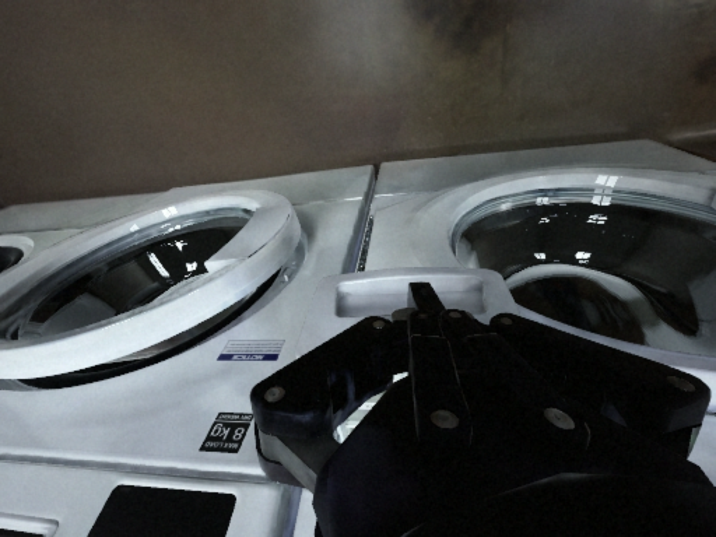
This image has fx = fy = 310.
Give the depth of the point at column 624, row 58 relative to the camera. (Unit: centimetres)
approx. 74.4 centimetres

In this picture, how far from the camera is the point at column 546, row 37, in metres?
approx. 0.742 metres

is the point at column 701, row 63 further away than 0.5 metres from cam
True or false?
true

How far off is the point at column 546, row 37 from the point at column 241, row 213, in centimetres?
approx. 82.5 centimetres

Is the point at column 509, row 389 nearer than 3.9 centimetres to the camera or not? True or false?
false

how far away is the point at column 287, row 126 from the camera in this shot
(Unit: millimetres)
approx. 936 millimetres

